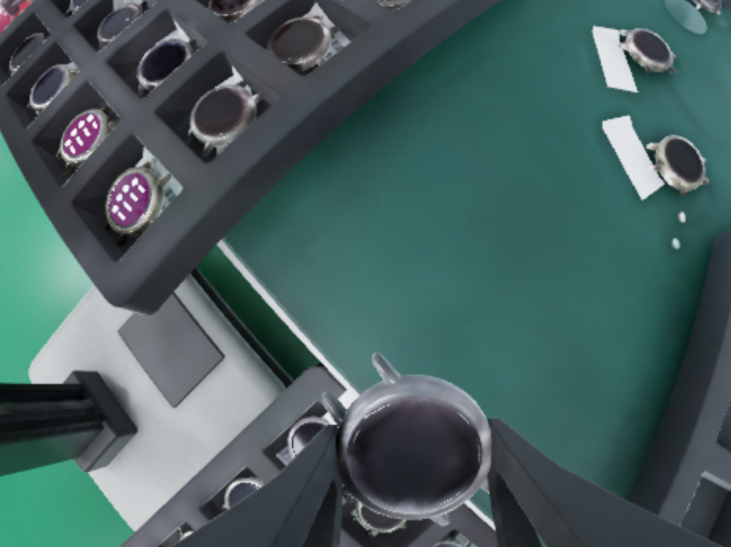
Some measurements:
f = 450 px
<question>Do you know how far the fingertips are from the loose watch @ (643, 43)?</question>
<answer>About 13.0 inches.</answer>
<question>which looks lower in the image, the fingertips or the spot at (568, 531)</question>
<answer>The spot at (568, 531).</answer>
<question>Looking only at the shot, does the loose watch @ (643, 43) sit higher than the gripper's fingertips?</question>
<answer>Yes.</answer>
